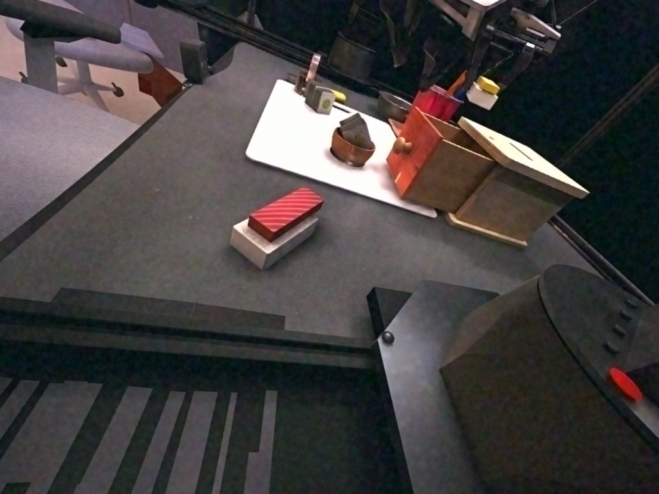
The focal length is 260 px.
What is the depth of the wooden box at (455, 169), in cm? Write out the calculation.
True size: about 25.6 cm
Edge pixels: (395, 139), (551, 217)
Apparent size = sqrt((551 - 395)^2 + (217 - 139)^2) = 174 px
Distance from the camera = focal length * true size / apparent size = 260 * 25.6 / 174 = 38.3 cm
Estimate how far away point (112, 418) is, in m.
0.120
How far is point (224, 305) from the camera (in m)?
0.177
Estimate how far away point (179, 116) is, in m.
0.324
